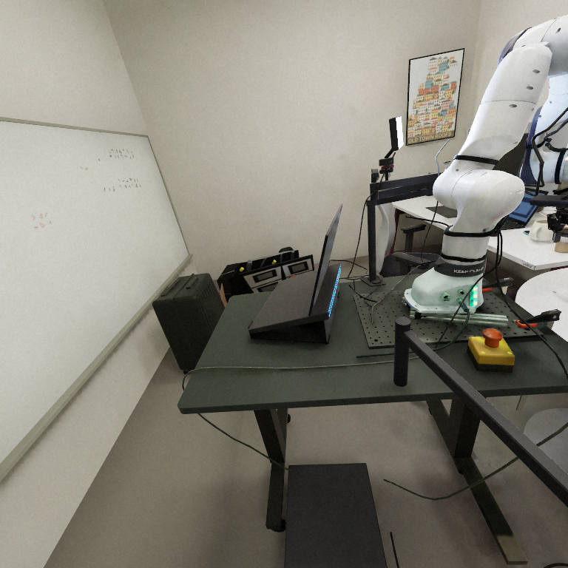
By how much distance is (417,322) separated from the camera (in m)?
0.833

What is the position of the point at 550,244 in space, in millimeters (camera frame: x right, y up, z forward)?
(1405, 209, 1385)

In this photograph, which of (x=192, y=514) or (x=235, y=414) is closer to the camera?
(x=192, y=514)

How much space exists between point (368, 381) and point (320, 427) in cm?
98.3

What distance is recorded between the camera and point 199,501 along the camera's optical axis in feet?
4.127

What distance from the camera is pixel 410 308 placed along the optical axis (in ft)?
2.908

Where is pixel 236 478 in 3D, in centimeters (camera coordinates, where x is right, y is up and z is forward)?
(-23.9, -97.7, 131.8)

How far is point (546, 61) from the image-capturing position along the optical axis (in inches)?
21.69

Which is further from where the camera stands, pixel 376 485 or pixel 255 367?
pixel 376 485

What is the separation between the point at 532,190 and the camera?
1.628 m

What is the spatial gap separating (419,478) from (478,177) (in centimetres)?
127.3

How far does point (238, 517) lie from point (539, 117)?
183.3 cm

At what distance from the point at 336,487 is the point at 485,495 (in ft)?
1.877

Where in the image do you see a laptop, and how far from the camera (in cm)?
[292, 306], 88.2 cm

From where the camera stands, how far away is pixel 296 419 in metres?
1.550

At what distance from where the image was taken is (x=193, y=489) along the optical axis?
1306 millimetres

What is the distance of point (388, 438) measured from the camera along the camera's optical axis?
1.369 m

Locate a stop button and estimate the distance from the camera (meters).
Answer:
(491,360), 0.626 meters

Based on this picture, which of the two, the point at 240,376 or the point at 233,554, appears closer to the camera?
the point at 240,376
